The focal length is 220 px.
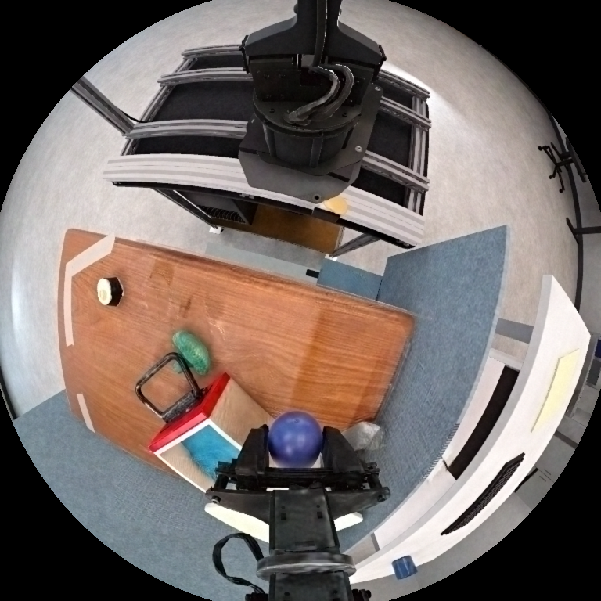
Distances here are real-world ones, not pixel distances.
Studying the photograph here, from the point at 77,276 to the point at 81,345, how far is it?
11.5 cm

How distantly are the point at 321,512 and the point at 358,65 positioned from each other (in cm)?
26.7

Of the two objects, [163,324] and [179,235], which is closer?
[163,324]

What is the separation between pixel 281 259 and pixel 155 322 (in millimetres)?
689

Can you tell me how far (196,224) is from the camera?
2.755 feet

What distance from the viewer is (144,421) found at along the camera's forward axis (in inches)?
9.56

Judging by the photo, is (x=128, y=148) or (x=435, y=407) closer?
(x=435, y=407)

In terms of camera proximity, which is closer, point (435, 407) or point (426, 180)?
point (435, 407)

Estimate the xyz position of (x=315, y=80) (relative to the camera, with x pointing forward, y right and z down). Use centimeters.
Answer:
(12.3, 1.4, -20.0)

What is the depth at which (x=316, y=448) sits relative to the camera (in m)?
0.117

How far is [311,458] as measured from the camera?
116 millimetres

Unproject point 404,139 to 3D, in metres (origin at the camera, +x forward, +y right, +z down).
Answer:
(0.257, 0.172, -0.265)

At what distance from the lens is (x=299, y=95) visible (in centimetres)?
12.1

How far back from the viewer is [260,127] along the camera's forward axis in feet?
0.639

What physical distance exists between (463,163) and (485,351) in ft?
4.724

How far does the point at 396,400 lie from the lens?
0.821 ft

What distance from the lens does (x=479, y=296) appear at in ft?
0.481
